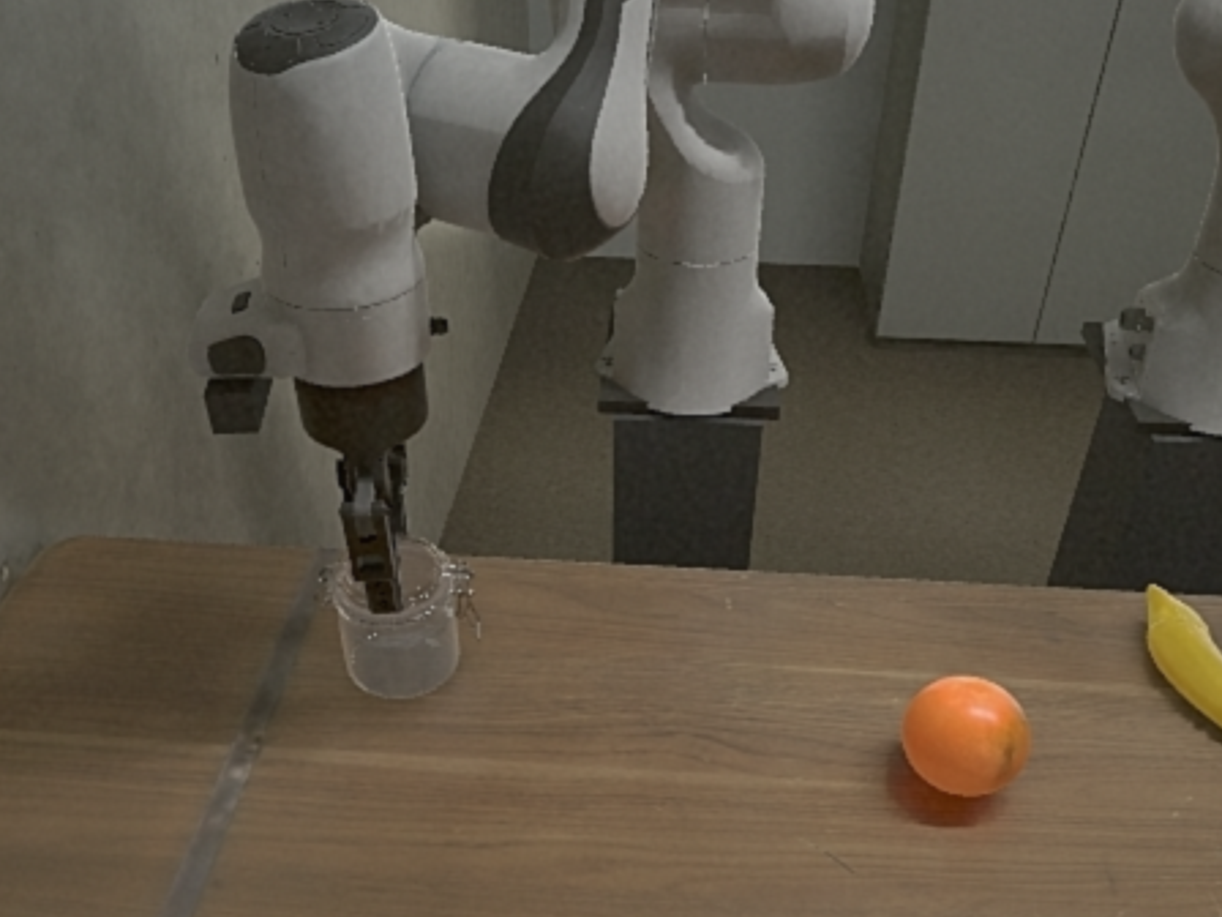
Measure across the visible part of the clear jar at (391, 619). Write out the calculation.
Actual size ≈ 9.4 cm
Edges: (341, 643), (469, 584)
Size in the image = √((469 − 341)² + (643 − 584)²) = 141 px
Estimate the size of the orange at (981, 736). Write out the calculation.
Actual size ≈ 7.6 cm
Edges: (902, 736), (1031, 736)
Size in the image = 1031 − 902 = 129 px
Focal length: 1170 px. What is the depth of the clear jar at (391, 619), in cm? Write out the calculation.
Depth = focal length × actual size / size in the image = 1170 × 9.4 / 141 = 78.0 cm
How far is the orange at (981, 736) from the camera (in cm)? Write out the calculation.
Depth = focal length × actual size / size in the image = 1170 × 7.6 / 129 = 68.9 cm
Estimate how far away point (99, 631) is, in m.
0.856
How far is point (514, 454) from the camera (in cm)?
264.2
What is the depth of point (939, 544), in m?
2.399
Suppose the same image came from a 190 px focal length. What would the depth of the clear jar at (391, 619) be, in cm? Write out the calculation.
Depth = focal length × actual size / size in the image = 190 × 9.4 / 141 = 12.7 cm
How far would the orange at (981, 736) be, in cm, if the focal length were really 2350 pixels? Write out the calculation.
Depth = focal length × actual size / size in the image = 2350 × 7.6 / 129 = 138.4 cm
